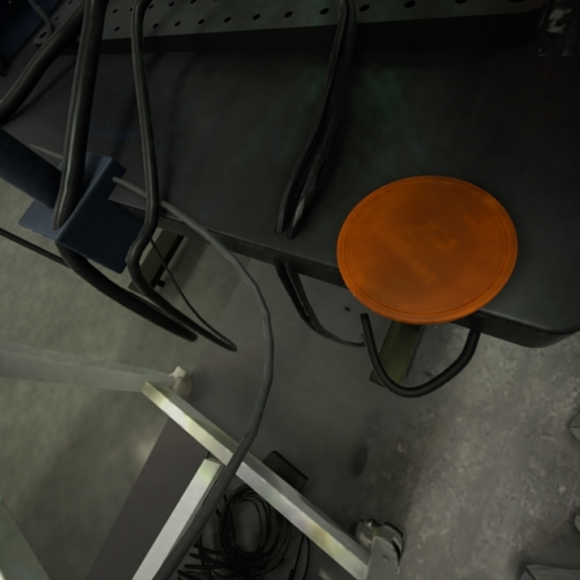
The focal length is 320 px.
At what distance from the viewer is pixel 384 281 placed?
0.126 metres

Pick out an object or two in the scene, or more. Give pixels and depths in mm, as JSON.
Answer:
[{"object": "thick black cable", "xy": [68, 204], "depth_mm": 194}, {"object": "round orange coaster", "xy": [412, 229], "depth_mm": 131}]

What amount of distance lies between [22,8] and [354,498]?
1.055m

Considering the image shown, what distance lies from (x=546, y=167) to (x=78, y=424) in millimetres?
1427

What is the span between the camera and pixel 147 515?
0.936 metres

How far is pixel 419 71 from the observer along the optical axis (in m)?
0.166

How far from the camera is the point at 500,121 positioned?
5.51 inches

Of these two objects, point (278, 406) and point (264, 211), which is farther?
point (278, 406)

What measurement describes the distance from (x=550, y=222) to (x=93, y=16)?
28.6cm

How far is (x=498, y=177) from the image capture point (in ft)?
0.429

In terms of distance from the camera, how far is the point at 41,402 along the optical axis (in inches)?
48.19

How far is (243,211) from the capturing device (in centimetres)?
16.9

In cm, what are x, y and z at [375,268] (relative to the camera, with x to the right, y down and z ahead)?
(3.5, -0.9, 13.0)

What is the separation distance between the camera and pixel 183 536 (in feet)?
0.281

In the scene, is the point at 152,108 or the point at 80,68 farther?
the point at 152,108

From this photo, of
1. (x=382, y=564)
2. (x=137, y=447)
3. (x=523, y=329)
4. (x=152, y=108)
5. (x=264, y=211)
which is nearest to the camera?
(x=523, y=329)

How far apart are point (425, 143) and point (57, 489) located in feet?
4.759

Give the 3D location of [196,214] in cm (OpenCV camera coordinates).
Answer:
(-5.3, -4.3, 17.9)
